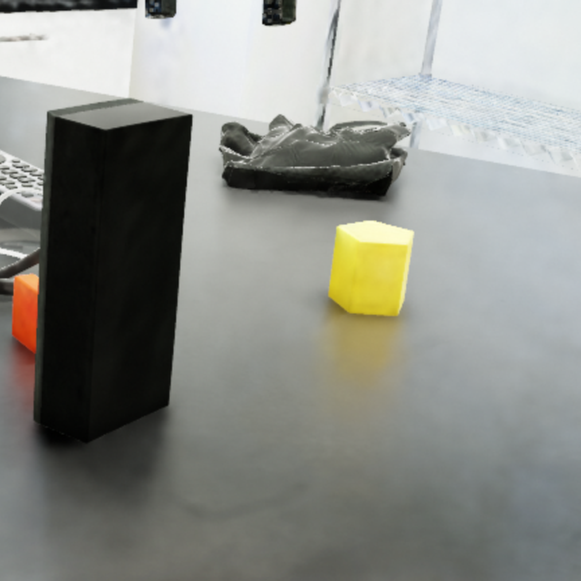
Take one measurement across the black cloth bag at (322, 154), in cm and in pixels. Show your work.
Actual span ≈ 13.1 cm
Endpoints: (219, 150), (406, 158)
Span in the image = sqrt((406 - 219)^2 + (158 - 150)^2) = 187 px
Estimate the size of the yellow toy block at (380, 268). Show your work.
Actual span ≈ 4.1 cm
Endpoints: (332, 263), (407, 272)
Span in the image = sqrt((407 - 332)^2 + (272 - 263)^2) = 76 px
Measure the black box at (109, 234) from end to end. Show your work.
Actual span ≈ 13.3 cm
Endpoints: (93, 441), (121, 99)
Span in the image = sqrt((121 - 93)^2 + (441 - 99)^2) = 343 px
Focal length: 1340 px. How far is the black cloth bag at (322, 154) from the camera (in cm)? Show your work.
Distance = focal length * actual span / span in the image = 1340 * 13.1 / 187 = 93.9 cm
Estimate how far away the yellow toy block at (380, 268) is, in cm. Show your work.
Distance = focal length * actual span / span in the image = 1340 * 4.1 / 76 = 72.3 cm
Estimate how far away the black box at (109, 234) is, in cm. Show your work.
Distance = focal length * actual span / span in the image = 1340 * 13.3 / 343 = 52.0 cm
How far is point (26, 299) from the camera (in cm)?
60.2
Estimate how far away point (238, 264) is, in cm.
75.0
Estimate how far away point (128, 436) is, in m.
0.534
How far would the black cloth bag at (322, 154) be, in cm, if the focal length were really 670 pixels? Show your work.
Distance = focal length * actual span / span in the image = 670 * 13.1 / 187 = 46.9 cm
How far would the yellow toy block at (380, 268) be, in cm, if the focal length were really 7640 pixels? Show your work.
Distance = focal length * actual span / span in the image = 7640 * 4.1 / 76 = 412.2 cm
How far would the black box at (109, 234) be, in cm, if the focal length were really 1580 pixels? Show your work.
Distance = focal length * actual span / span in the image = 1580 * 13.3 / 343 = 61.3 cm
